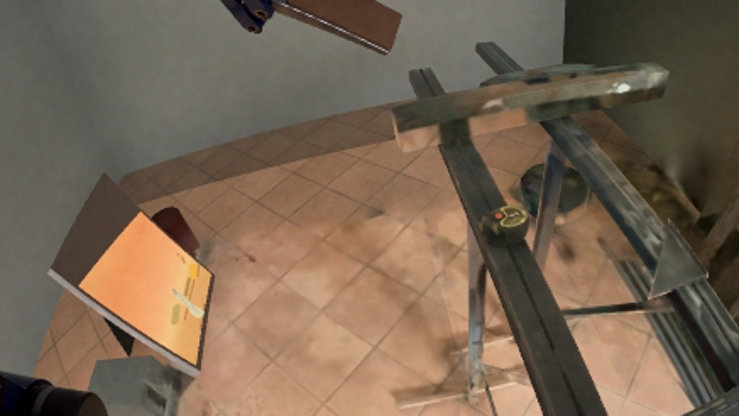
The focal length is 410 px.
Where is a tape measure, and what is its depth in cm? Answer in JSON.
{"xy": [494, 224], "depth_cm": 61.3}
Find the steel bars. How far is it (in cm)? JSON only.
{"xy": [699, 367], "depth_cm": 127.8}
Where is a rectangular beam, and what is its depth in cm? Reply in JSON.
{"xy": [528, 93], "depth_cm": 79.9}
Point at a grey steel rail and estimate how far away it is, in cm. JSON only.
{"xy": [582, 146], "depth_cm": 78.8}
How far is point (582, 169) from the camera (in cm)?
75.8
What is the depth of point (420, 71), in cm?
113.9
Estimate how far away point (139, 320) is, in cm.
133.7
